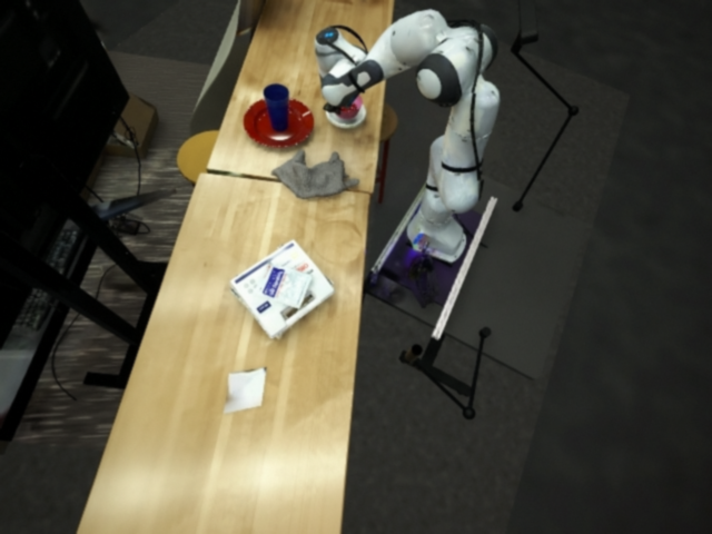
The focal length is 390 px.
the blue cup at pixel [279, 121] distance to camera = 4.6 ft.
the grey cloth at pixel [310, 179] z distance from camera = 4.4 ft.
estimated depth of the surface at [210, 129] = 7.9 ft.
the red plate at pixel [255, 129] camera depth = 4.8 ft.
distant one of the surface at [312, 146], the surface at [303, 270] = The surface at [312, 146].
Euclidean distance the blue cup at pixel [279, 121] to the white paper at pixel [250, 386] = 3.0 ft.
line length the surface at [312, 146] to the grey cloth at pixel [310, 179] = 0.6 ft.
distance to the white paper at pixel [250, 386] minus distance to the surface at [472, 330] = -0.9 ft.
